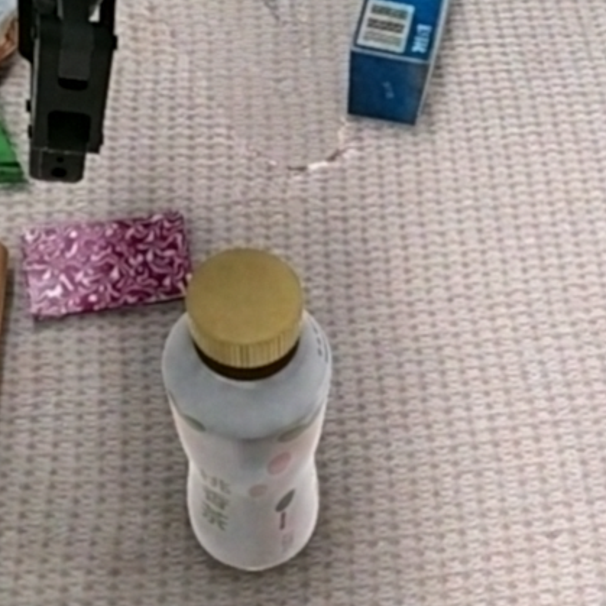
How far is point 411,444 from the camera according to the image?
0.536 metres

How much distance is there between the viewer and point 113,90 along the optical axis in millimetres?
662

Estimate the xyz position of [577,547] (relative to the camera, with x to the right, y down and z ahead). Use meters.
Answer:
(0.139, 0.123, 0.506)

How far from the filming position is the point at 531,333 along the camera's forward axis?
22.68 inches

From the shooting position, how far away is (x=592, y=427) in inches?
21.43

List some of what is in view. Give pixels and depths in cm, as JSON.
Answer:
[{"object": "pink patterned rectangle", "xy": [133, 245], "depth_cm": 59.1}, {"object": "blue box", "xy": [411, 23], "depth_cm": 62.7}]

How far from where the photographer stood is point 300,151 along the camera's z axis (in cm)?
64.2

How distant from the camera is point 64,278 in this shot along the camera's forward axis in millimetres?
578

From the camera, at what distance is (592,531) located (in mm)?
511

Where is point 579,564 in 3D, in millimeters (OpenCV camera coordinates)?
(139, 131, 501)

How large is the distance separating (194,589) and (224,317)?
20.2cm

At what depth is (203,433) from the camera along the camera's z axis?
371 millimetres
